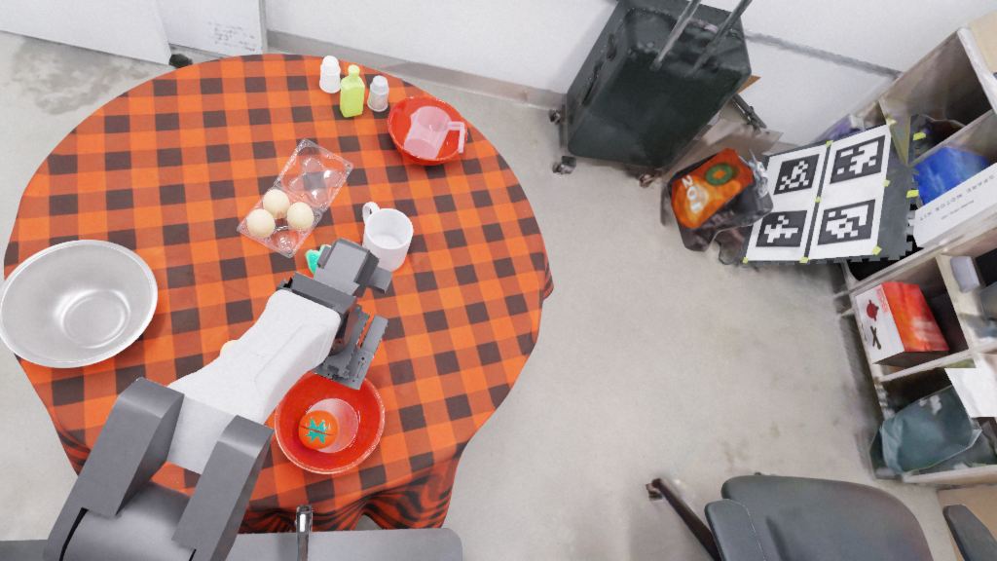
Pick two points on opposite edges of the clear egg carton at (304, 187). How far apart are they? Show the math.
True size ~ 21.5 cm
Edges: (263, 244), (331, 152)
Size in pixels = sqrt((331 - 263)**2 + (244 - 152)**2) = 114 px
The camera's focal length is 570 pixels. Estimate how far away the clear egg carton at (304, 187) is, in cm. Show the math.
Distance from the camera = focal length * true size / size in pixels = 570 * 21.5 / 114 = 107.5 cm
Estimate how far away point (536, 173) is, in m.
2.22
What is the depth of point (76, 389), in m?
0.85
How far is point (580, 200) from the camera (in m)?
2.22
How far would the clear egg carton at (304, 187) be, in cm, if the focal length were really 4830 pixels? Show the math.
Distance from the camera = focal length * true size / size in pixels = 4830 * 21.5 / 114 = 910.9 cm
